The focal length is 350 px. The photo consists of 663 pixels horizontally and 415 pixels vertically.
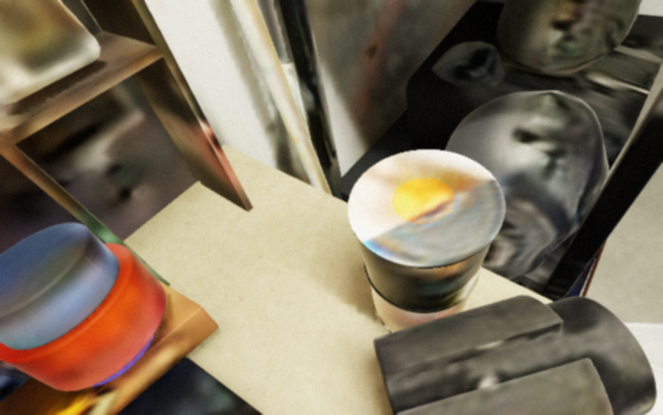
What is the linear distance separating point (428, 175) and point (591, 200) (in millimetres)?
424

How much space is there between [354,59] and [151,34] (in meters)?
0.603

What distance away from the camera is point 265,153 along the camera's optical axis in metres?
0.696

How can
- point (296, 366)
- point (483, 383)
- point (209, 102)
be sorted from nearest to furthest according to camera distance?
point (483, 383) < point (296, 366) < point (209, 102)

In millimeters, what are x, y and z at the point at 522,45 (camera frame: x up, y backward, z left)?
(319, -685, -375)

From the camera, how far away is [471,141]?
582mm

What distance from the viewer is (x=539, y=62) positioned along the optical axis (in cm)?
67.7

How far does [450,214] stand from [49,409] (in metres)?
0.327

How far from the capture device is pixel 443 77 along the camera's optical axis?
2.464ft

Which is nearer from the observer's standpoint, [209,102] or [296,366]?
[296,366]

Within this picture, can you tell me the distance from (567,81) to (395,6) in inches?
16.73

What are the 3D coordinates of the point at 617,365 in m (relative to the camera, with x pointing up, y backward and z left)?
(-0.087, -0.193, -0.158)

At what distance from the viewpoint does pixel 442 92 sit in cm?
74.7

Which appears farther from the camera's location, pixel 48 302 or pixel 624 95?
pixel 624 95

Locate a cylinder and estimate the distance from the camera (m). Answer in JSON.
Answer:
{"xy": [406, 239], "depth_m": 0.204}

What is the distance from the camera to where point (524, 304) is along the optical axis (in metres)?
0.221

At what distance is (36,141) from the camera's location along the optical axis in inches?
12.97

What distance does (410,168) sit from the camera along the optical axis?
0.241 meters
